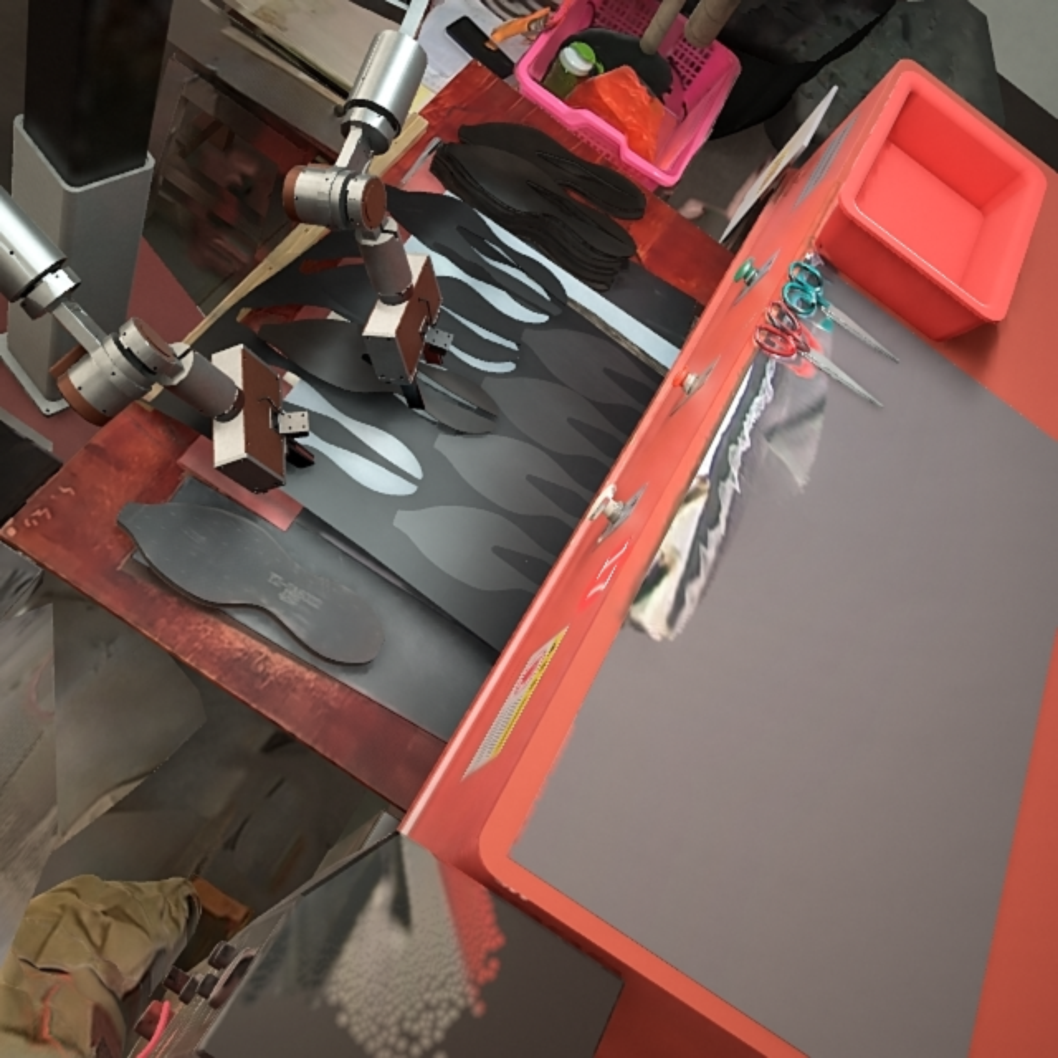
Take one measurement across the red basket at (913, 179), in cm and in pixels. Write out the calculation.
True size ≈ 26.6 cm
Edges: (858, 156), (1018, 276)
Size in pixels = √((1018 - 858)² + (276 - 156)²) = 200 px
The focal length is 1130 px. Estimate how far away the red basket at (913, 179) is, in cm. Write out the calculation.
Distance from the camera = focal length · true size / size in pixels = 1130 · 26.6 / 200 = 150.3 cm
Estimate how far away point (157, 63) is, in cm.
144.4
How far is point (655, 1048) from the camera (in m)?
1.092
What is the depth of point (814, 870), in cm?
107.3
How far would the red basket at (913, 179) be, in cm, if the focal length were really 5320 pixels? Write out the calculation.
Distance from the camera = focal length · true size / size in pixels = 5320 · 26.6 / 200 = 707.6 cm
